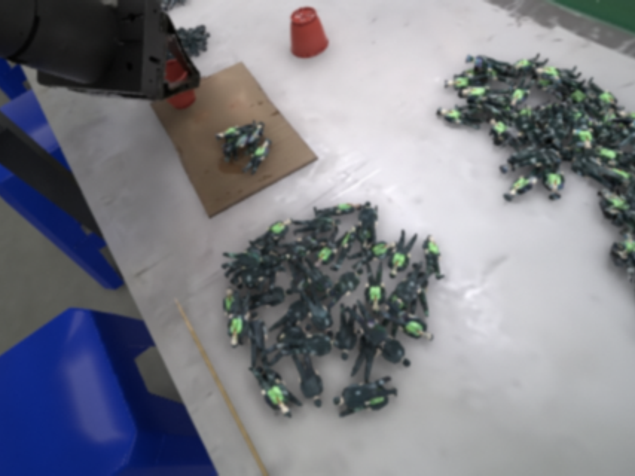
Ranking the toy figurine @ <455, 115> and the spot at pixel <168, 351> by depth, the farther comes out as the toy figurine @ <455, 115>.
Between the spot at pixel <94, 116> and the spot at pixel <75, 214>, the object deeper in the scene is the spot at pixel <75, 214>.
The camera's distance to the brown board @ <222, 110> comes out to 13.8 inches.
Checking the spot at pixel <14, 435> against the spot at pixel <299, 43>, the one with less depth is the spot at pixel <299, 43>.
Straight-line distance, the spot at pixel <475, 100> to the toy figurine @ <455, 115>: 0.7 inches.
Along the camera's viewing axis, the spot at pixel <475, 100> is 11.1 inches out.
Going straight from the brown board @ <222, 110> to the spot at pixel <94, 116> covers 5.7 inches.
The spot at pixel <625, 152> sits 10.1 inches from the camera.
